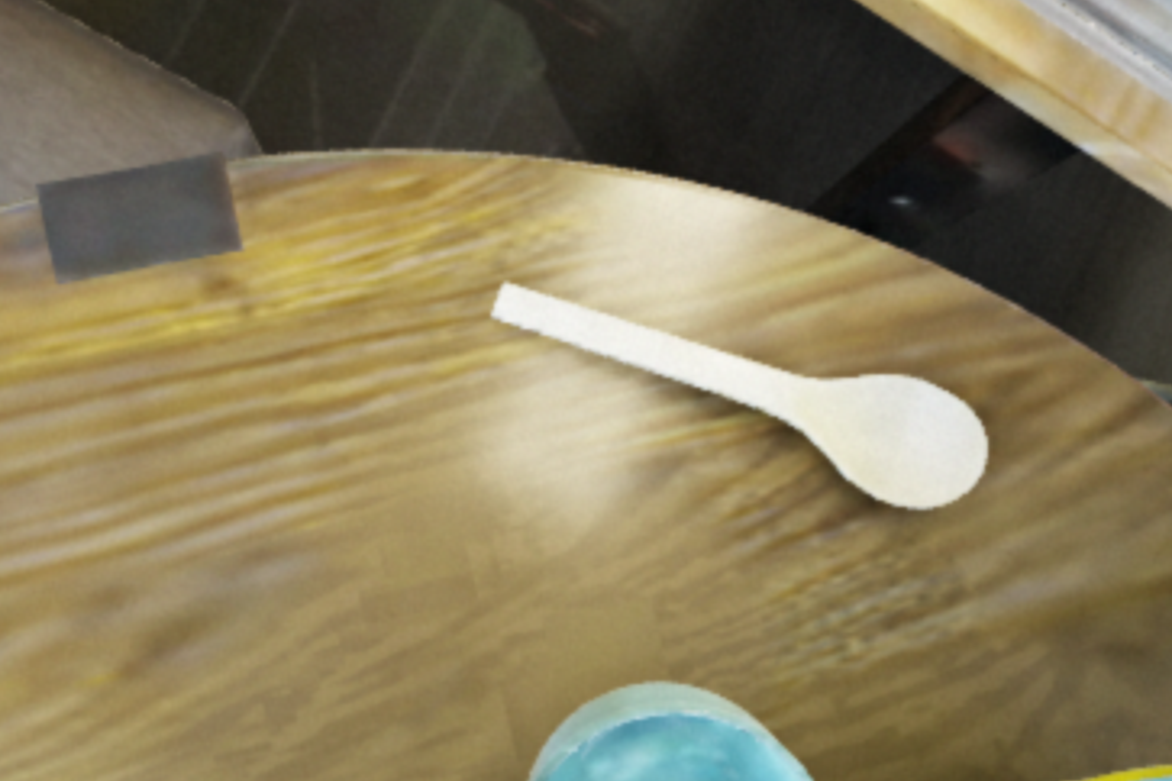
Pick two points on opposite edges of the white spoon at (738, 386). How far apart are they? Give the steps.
True size ≈ 14.7 cm
Opposite edges: (494, 305), (983, 468)
Size in pixels = sqrt((983 - 494)^2 + (468 - 305)^2) = 515 px
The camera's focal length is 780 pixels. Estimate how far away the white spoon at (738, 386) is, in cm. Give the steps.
Depth = focal length * true size / size in pixels = 780 * 14.7 / 515 = 22.3 cm
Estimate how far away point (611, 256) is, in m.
0.226
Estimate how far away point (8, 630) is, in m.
0.208
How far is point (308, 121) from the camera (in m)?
1.251
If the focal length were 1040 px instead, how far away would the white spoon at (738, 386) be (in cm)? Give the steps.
Depth = focal length * true size / size in pixels = 1040 * 14.7 / 515 = 29.7 cm
